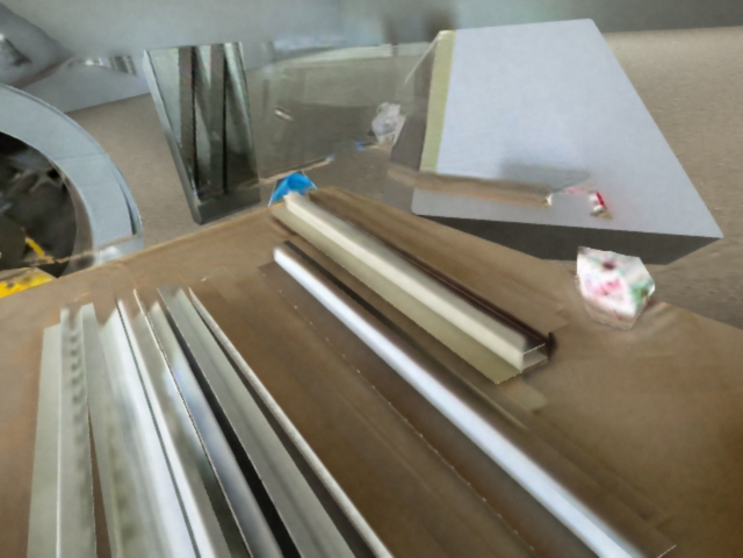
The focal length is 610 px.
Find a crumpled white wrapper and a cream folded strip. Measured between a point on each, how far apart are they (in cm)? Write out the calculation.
Crumpled white wrapper: at (622, 279), depth: about 50.5 cm
Cream folded strip: at (461, 319), depth: about 48.7 cm
Offset across the image: about 13.9 cm
Depth offset = 50.5 - 48.7 = 1.8 cm
Total distance = sqrt(offset across the image^2 + depth offset^2) = sqrt(13.9^2 + 1.8^2) = 14.0 cm
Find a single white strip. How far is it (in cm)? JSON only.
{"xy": [394, 360], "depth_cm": 45.1}
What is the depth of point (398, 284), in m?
0.58
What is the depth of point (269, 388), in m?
0.42
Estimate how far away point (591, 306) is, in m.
0.48
